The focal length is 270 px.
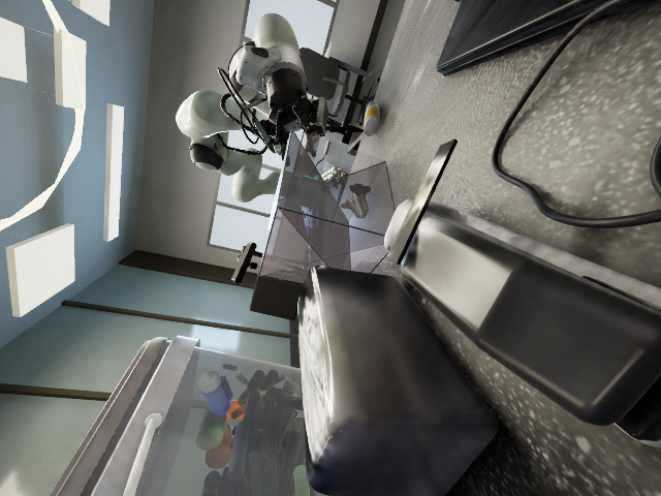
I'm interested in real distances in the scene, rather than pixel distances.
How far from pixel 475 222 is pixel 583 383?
11.4cm

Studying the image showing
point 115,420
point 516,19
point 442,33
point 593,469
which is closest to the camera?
point 593,469

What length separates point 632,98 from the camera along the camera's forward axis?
13.3 centimetres

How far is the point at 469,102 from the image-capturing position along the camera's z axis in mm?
254

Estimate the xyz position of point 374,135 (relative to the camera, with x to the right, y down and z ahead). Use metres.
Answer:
(0.083, -0.210, 0.505)

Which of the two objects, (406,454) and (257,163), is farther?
(257,163)

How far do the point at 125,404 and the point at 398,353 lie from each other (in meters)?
0.244

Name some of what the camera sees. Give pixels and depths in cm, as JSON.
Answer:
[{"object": "white bottle", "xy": [373, 121], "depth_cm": 47.9}]

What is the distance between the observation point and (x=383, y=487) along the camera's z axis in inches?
6.36

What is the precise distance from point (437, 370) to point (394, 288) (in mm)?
97

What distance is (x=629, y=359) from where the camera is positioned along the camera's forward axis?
0.076 metres

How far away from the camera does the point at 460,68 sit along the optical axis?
271 mm

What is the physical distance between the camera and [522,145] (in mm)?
188

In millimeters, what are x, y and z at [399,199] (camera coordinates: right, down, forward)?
(89, -62, 348)

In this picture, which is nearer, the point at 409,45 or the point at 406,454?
the point at 406,454

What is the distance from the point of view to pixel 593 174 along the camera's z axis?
5.58 inches

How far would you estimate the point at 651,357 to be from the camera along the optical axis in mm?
74

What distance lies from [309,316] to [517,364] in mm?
161
